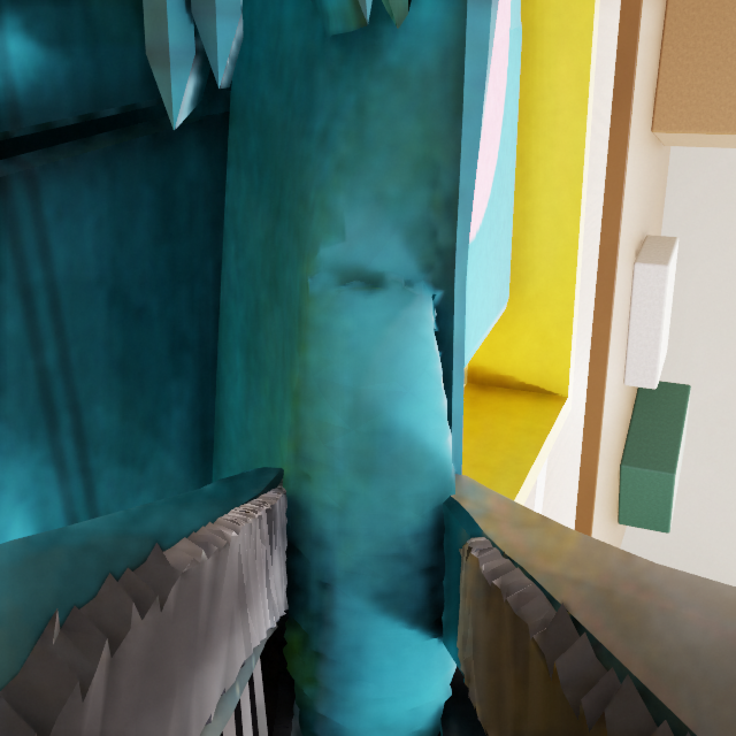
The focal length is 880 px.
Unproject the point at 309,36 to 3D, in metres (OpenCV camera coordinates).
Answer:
(-0.006, -0.035, 0.093)

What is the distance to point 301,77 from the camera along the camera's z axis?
9.4cm

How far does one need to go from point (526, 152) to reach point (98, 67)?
0.187 meters

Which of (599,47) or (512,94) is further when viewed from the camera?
(599,47)

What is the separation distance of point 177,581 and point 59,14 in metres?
0.086

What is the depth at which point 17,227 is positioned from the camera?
9.6cm

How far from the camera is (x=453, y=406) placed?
73 mm

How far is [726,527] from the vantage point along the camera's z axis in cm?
188.1

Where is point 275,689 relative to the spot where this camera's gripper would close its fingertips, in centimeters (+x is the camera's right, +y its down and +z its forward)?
(-0.6, 0.8, -1.5)

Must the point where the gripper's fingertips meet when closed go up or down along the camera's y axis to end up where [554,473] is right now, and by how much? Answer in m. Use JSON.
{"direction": "down", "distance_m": 0.048}

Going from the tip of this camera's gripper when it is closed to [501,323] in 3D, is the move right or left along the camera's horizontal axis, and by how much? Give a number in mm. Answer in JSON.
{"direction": "right", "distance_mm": 45}

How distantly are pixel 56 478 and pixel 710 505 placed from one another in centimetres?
195.2

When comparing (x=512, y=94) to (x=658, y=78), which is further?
(x=658, y=78)

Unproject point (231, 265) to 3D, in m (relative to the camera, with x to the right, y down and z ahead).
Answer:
(-0.019, -0.014, 0.123)

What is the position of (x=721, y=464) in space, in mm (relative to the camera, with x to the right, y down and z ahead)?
(739, 201, 1846)

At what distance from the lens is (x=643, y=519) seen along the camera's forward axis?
154.8cm

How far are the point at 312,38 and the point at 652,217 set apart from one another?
147.1cm

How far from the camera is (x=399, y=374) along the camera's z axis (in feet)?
0.208

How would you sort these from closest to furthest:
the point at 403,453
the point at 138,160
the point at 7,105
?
the point at 403,453 → the point at 7,105 → the point at 138,160

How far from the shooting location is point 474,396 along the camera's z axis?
0.297 meters

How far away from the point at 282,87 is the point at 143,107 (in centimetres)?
2.5

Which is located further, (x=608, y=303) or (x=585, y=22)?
(x=608, y=303)

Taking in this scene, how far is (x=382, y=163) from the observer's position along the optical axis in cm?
7.6

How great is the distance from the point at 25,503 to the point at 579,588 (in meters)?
0.083

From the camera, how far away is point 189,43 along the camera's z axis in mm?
73

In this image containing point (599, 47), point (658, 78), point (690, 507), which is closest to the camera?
point (599, 47)

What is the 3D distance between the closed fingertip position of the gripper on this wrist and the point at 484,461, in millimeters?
179
